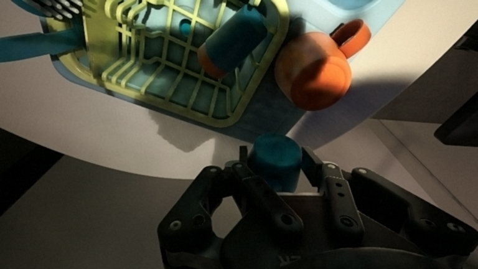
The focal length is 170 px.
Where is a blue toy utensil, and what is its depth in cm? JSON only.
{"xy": [69, 38], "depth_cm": 14.2}
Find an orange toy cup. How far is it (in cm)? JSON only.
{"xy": [312, 66], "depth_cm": 12.0}
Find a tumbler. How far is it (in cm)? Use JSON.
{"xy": [207, 63], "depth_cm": 17.8}
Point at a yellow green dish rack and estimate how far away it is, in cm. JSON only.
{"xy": [99, 47], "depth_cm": 16.1}
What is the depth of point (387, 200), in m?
0.098
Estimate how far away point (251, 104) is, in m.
0.191
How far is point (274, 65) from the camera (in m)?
0.160
